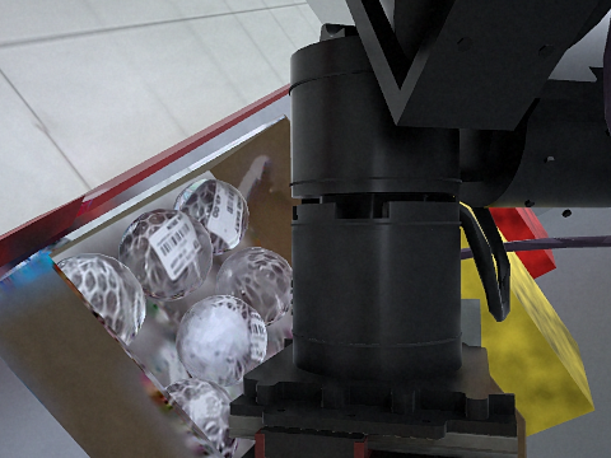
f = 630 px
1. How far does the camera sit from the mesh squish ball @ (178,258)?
33.0 cm.
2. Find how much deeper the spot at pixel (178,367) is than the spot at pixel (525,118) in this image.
14.6 cm.
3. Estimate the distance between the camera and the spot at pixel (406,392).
17.7 cm.
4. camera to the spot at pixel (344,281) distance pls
19.3 cm.
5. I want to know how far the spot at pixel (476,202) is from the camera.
23.1 cm.
